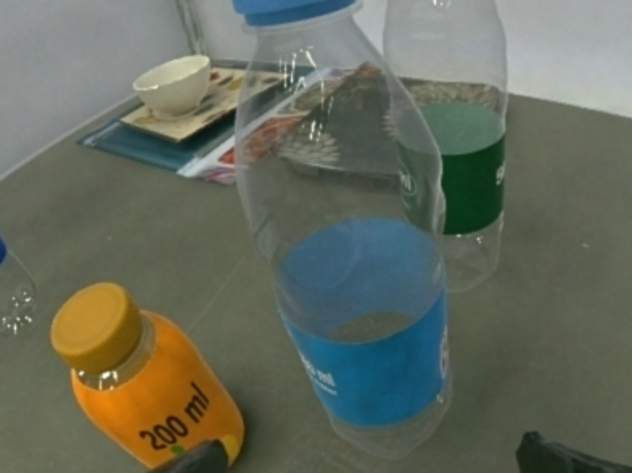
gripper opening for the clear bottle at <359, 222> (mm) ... 58
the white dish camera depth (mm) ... 549
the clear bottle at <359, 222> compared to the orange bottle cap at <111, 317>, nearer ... clear bottle
